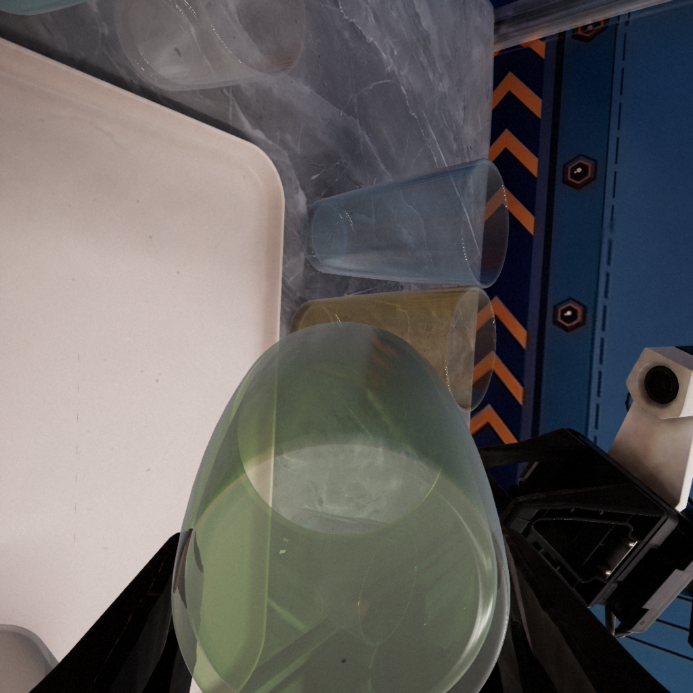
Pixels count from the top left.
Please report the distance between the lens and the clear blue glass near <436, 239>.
Depth: 12.4in.
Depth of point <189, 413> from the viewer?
Point <189, 413> sits about 12.5in away.
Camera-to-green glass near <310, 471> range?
2.9in or so.
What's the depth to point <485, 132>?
Close to 26.5in.
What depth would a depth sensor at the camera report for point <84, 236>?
Roughly 10.1in.
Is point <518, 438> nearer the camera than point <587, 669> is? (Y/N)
N
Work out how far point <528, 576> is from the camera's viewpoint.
That's 3.1in.
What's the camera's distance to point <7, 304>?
It's 9.1in away.
